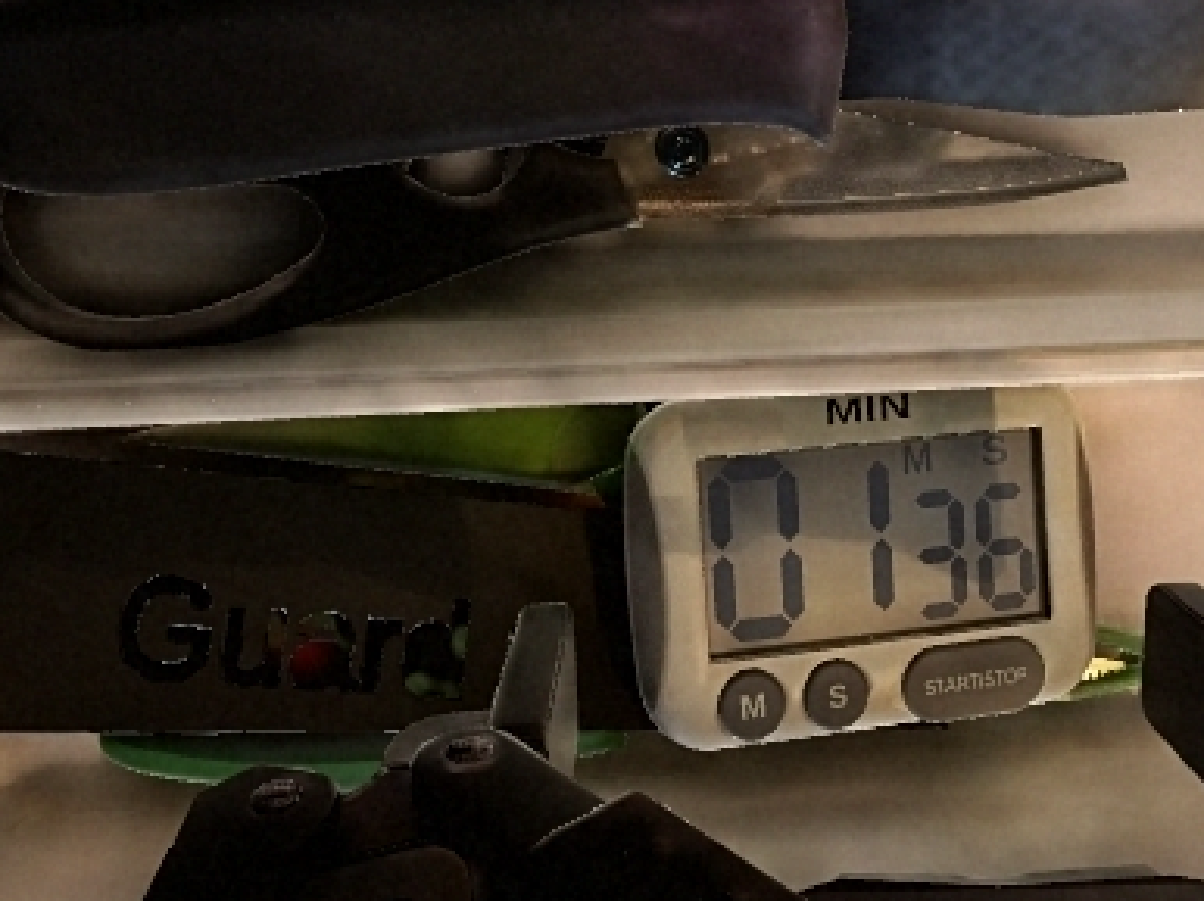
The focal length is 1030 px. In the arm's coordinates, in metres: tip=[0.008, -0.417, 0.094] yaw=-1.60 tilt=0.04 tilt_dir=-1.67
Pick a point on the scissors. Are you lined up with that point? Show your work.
Scissors: at (884, 160)
Going straight down, the gripper lands at: (822, 588)
Gap right in the picture ≈ 0.015 m
Gap up in the picture ≈ 0.072 m
Picture right, in the arm's axes = (cos(yaw), sin(yaw)) = (cos(-1.60), sin(-1.60)) = (-0.029, -1.000)
Picture up, in the arm's axes = (-sin(yaw), cos(yaw)) = (1.000, -0.029)
Move = gap right × picture right + gap up × picture up = 0.015 × (-0.029, -1.000) + 0.072 × (1.000, -0.029) = (0.072, -0.017) m
Goal = tip + move = (0.008, -0.417) + (0.072, -0.017) = (0.080, -0.434) m
Length of the move = √(0.072² + (-0.017)²) = 0.074 m
Lined up (within 0.02 m)? 0.074 ≥ 0.02, so no
